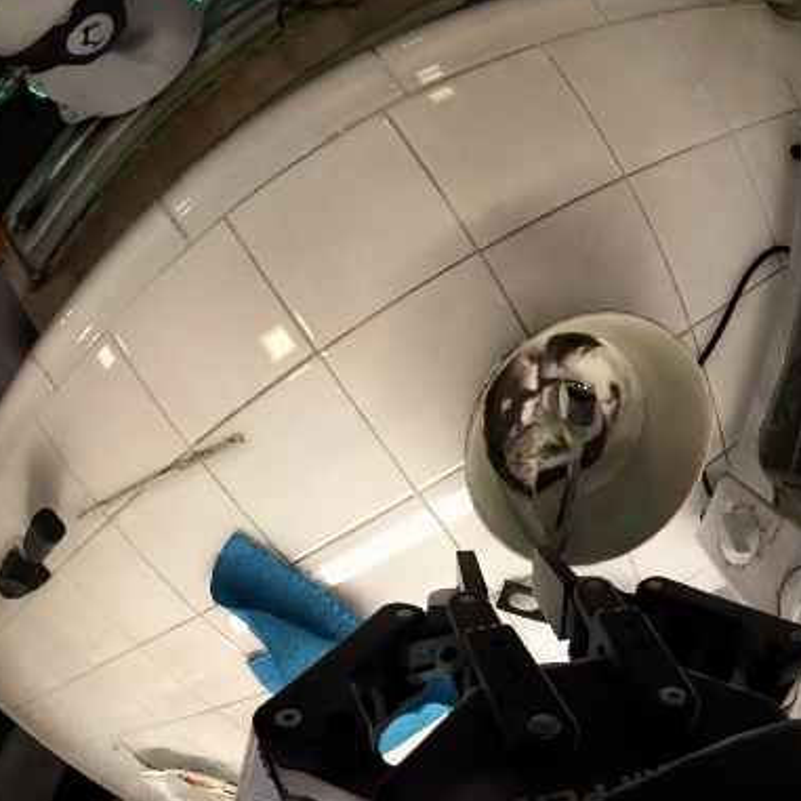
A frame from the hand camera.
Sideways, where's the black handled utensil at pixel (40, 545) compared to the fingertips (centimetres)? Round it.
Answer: 32 cm left
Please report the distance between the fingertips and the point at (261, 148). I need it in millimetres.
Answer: 256 mm
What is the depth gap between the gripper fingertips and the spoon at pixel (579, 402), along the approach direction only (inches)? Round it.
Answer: 4 in
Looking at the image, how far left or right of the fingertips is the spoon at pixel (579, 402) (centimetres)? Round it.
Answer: 7 cm right
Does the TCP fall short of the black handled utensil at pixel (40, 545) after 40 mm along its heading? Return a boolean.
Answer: True
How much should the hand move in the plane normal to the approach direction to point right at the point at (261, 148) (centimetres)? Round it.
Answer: 12 cm left and 21 cm up
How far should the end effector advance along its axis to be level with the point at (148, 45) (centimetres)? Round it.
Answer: 7 cm
